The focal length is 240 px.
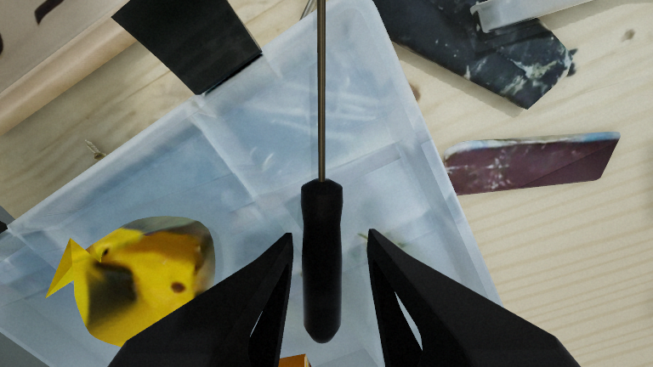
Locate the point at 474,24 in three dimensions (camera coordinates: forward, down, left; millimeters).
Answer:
(119, -80, -74)

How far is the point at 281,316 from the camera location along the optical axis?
0.094 metres

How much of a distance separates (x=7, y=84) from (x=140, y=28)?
0.116m

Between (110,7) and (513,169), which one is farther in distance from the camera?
(513,169)

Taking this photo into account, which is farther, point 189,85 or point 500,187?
point 500,187

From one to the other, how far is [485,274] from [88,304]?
0.642ft

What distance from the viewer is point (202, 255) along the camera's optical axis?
0.114m

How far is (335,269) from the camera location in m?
0.109

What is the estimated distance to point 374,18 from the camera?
89 millimetres

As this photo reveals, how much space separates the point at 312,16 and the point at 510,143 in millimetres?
136

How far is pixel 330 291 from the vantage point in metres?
0.112

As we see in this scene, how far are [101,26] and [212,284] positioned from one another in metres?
0.141

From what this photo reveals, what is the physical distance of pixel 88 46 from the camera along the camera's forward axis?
120 mm

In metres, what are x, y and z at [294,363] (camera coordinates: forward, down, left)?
(0.148, 0.112, 0.020)

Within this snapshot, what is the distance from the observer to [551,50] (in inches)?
4.89

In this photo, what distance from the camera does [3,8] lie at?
0.112 meters

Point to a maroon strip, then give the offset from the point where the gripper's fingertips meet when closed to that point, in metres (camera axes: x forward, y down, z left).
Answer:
[536, 160], offset (0.031, -0.043, -0.130)
